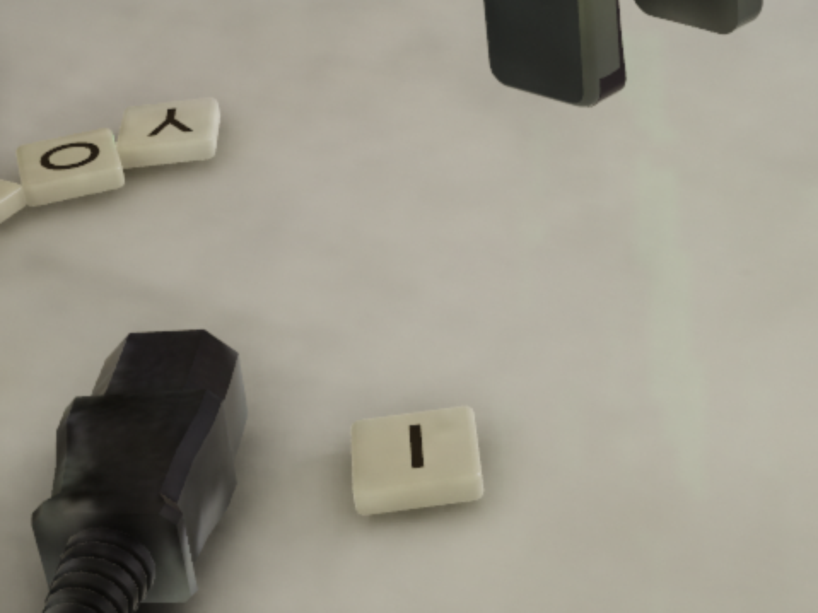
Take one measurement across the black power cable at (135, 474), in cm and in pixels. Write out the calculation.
Actual size ≈ 2.7 cm
Endpoints: (56, 451), (230, 502)
Size in the image = sqrt((230 - 56)^2 + (502 - 451)^2) = 181 px
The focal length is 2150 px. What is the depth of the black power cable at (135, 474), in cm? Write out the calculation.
Distance from the camera = focal length * actual size / size in the image = 2150 * 2.7 / 181 = 32.1 cm
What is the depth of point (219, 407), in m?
0.312
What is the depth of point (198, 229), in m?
0.393
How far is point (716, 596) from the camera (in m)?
0.291
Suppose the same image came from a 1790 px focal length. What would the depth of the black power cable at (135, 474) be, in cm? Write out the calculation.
Distance from the camera = focal length * actual size / size in the image = 1790 * 2.7 / 181 = 26.7 cm
